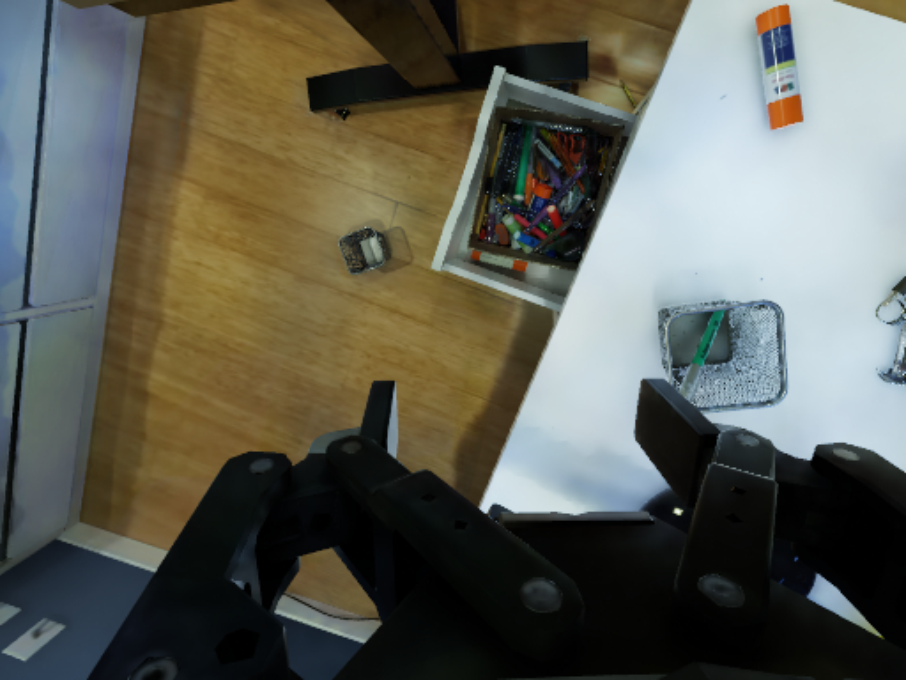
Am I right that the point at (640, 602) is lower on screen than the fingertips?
yes

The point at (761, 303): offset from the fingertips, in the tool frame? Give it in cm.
right by 25.9 cm, down by 4.3 cm, forward by 26.6 cm

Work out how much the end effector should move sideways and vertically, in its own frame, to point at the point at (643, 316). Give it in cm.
right by 21.0 cm, down by 8.9 cm

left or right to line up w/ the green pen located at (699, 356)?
right

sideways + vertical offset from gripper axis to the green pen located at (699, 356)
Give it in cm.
right by 23.7 cm, down by 10.8 cm

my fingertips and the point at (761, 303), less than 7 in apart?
no

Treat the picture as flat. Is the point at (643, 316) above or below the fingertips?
above

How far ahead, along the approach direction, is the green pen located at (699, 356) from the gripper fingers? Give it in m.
0.310 m

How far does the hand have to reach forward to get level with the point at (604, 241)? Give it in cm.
40.6 cm

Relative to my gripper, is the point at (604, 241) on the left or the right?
right

